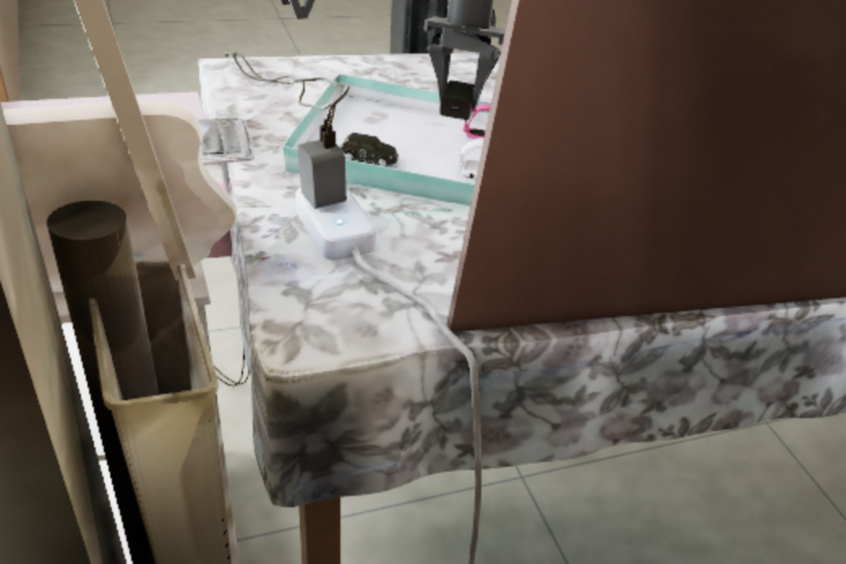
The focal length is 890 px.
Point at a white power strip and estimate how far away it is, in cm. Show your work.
Location: (333, 242)
Edge pixels: (311, 235), (360, 205)
Apparent size = √((360 − 311)² + (235 − 205)²) = 57 px
Real size ≈ 6.7 cm
Distance = focal length × real size ÷ apparent size = 890 × 6.7 ÷ 57 = 104.6 cm
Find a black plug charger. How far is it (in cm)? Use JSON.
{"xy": [454, 102], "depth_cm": 115.9}
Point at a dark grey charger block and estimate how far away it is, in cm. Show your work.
Location: (324, 192)
Edge pixels: (319, 131), (325, 207)
Apparent size = √((325 − 319)² + (207 − 131)²) = 76 px
Real size ≈ 8.4 cm
Distance = focal length × real size ÷ apparent size = 890 × 8.4 ÷ 76 = 98.4 cm
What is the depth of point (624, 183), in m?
0.821
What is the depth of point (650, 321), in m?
0.982
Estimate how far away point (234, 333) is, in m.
2.012
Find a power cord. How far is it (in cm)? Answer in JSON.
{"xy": [477, 517], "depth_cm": 104.6}
